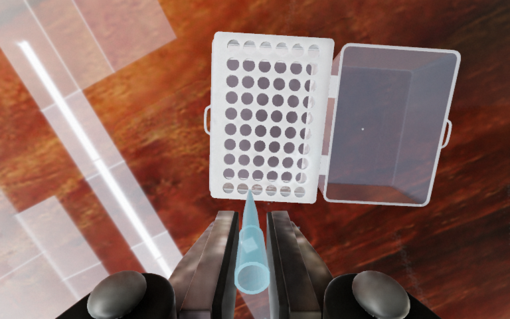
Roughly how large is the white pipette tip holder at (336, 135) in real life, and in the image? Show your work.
Real size ≈ 19.0 cm
Edge pixels: (204, 114), (451, 129)
Size in pixels = √((451 - 204)² + (129 - 114)²) = 247 px
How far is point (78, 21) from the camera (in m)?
0.183
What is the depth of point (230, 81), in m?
0.189
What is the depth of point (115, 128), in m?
0.199
